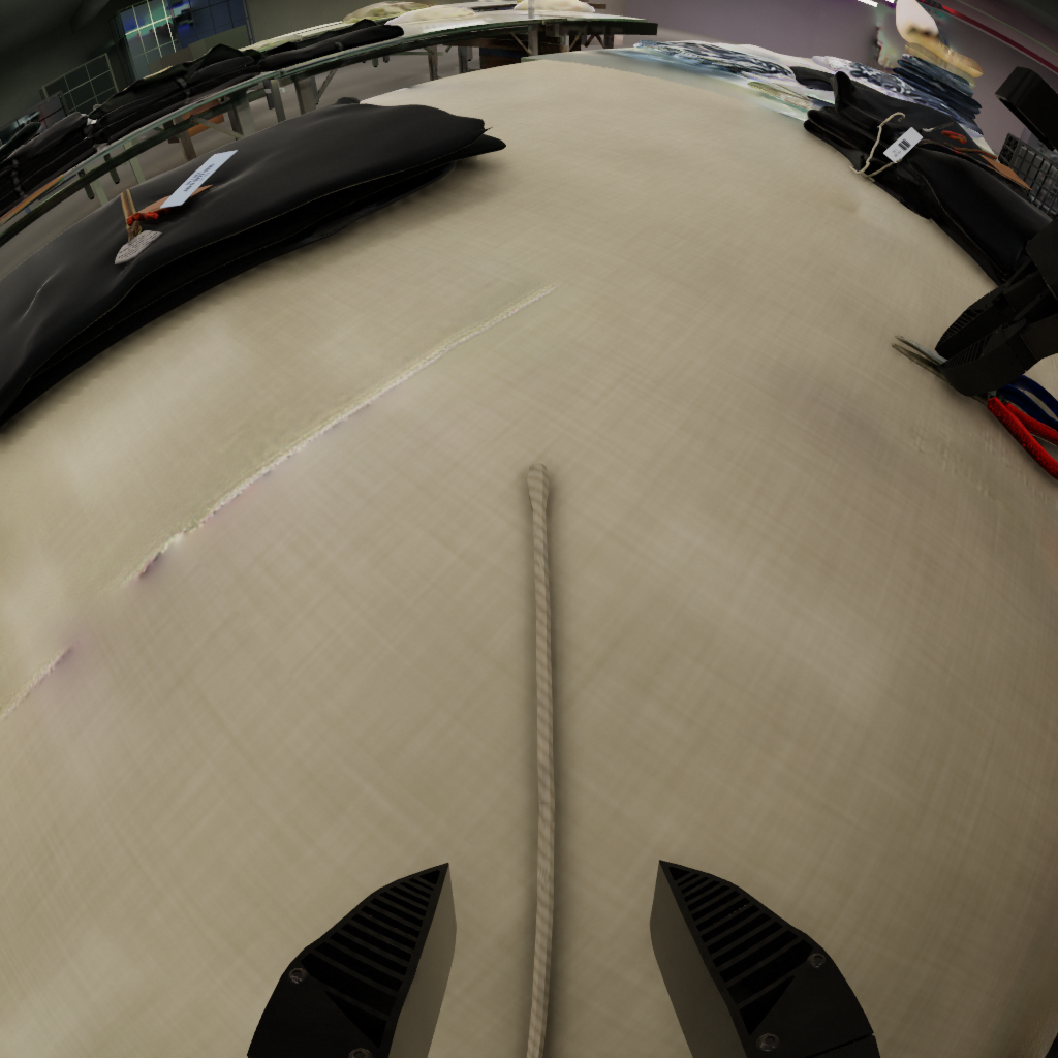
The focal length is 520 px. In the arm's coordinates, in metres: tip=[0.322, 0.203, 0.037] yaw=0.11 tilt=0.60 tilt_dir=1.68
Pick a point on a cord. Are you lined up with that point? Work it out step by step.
Cord: pixel (541, 999)
Spot straight below the gripper: (547, 874)
Offset right in the image ≈ -0.002 m
Offset up in the image ≈ -0.047 m
Image right, in the arm's axes = (cos(yaw), sin(yaw)) = (cos(0.11), sin(0.11)) = (0.994, 0.110)
Image up, in the arm's axes = (-sin(yaw), cos(yaw)) = (-0.110, 0.994)
Move = offset right × image right + offset up × image up = -0.002 × (0.994, 0.110) + (-0.047) × (-0.110, 0.994) = (0.003, -0.047) m
New position = tip + move = (0.322, 0.203) + (0.003, -0.047) = (0.325, 0.156) m
Length of the move = √(0.003² + (-0.047)²) = 0.047 m
Lined up (within 0.02 m)? 0.047 ≥ 0.02, so no
